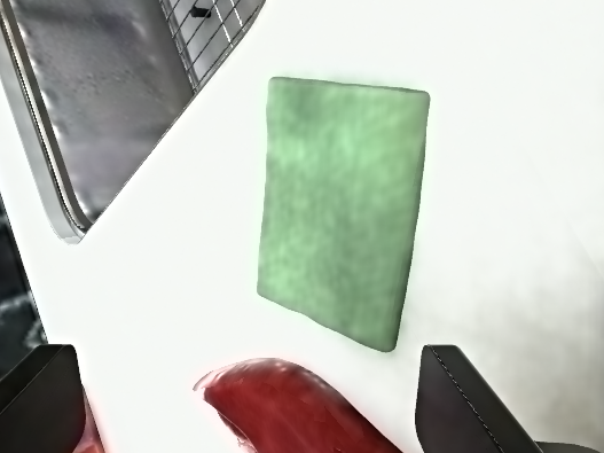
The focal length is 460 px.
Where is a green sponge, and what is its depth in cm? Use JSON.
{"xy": [335, 155], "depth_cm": 18.0}
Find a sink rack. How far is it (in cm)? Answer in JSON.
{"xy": [198, 10], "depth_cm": 58.7}
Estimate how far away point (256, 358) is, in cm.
26.0
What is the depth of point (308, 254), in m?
0.202
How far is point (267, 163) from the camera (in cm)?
20.9
